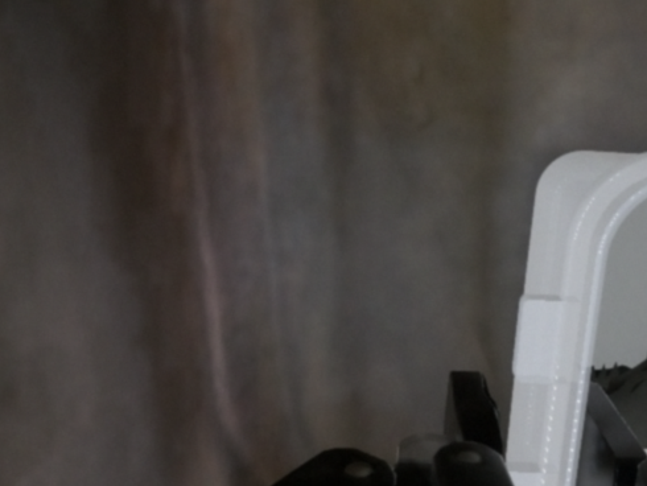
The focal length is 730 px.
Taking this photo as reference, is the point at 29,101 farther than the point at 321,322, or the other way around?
the point at 321,322

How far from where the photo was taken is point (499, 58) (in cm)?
20.6

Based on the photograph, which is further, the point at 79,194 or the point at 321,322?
the point at 321,322

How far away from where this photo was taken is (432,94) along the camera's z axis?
207 mm

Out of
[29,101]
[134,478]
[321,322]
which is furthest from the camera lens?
[321,322]

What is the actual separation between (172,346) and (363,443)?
0.085m

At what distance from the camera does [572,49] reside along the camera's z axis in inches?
8.09

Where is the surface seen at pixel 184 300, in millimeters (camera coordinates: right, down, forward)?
(-35, 14, 188)

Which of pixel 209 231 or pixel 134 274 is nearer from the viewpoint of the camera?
pixel 134 274

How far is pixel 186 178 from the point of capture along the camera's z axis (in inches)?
7.37

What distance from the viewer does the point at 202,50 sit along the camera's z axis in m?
0.188

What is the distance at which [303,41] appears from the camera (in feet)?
0.661

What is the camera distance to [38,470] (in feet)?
0.376

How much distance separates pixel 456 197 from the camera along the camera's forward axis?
0.706ft

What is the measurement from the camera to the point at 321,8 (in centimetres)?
20.0

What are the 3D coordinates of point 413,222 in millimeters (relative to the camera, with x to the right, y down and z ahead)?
(27, -6, 217)

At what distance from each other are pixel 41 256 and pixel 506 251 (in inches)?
5.64

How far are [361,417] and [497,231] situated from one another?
7.3cm

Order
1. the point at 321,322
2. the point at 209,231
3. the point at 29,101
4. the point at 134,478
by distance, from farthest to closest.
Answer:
the point at 321,322 → the point at 209,231 → the point at 134,478 → the point at 29,101

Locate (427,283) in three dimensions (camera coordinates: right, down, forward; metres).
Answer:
(0.032, 0.012, 0.222)

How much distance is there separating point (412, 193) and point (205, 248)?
0.205 feet

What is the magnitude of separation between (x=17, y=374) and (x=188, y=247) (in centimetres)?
8.2

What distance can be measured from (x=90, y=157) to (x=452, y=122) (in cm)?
11.1
